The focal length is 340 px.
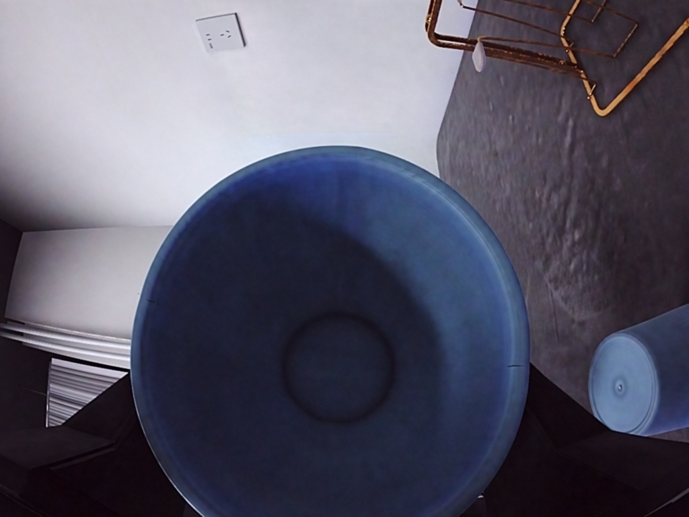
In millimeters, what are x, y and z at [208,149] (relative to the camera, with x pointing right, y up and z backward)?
(-409, 330, -952)

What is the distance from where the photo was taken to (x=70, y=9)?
1.371 ft

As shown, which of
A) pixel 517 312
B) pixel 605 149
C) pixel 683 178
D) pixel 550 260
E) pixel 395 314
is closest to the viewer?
pixel 517 312

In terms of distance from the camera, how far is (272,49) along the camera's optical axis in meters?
0.624

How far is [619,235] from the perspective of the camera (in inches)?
9.59

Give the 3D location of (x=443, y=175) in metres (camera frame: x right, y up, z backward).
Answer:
(0.258, 0.218, -0.862)

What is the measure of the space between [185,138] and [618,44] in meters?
1.009

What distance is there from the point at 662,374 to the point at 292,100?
0.850 meters

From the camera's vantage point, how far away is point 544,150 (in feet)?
1.206

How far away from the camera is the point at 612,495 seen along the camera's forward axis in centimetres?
3.4

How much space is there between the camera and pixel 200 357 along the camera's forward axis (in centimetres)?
8.5

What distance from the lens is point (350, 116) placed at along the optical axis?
0.835 metres

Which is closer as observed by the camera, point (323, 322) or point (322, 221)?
point (322, 221)

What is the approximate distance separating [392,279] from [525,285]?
0.399 m

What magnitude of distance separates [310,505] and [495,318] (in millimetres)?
61

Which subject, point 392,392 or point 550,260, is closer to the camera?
point 392,392

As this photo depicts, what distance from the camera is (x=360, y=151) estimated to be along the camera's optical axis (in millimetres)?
75

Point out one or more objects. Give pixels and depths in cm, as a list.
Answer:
- gold wire cup holder (480, 49): 21.7 cm
- blue cup (295, 354): 16.1 cm
